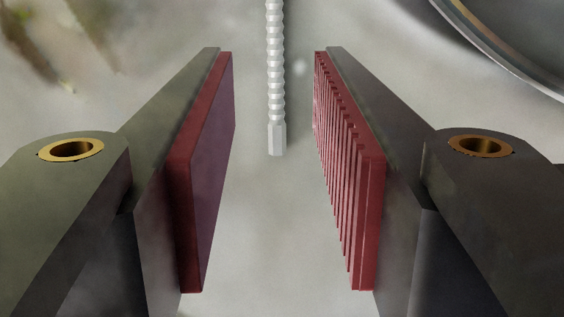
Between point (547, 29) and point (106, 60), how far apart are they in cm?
13.7

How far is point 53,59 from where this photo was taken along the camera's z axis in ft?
0.484

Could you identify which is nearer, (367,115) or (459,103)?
(367,115)

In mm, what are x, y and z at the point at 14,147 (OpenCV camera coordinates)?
(-90, -4, 155)

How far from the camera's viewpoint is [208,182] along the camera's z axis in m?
0.073

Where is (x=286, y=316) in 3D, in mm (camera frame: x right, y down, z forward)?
(2, 60, 174)

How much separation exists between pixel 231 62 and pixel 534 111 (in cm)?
10.4

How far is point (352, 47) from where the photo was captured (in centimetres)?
14.7

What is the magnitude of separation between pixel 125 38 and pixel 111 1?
0.038 feet

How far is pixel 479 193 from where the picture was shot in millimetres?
37

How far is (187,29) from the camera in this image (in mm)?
145

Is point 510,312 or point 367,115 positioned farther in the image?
point 367,115

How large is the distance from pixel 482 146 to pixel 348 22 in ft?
0.348

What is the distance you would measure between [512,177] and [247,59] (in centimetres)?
11.8

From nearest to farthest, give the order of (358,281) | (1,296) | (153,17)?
(1,296)
(358,281)
(153,17)

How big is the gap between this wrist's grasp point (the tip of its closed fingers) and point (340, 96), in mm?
43

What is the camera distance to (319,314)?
6.84 inches

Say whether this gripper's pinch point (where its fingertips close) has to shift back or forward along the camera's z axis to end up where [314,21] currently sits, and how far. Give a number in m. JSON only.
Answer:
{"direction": "forward", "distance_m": 0.023}

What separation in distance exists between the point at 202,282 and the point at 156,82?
99 mm

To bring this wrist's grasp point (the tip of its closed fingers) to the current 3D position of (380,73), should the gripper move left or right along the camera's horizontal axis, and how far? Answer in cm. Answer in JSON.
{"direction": "right", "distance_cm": 3.4}

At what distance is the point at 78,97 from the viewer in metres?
0.151

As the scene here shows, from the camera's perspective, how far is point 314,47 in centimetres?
14.7

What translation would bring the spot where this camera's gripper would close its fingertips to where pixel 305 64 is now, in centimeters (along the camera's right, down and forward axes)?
(1.0, -1.3, 2.6)

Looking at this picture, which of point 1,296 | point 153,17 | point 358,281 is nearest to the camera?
point 1,296

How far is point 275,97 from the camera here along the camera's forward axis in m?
0.146

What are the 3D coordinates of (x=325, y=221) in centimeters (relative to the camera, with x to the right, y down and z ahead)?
(1.6, 2.2, 16.4)
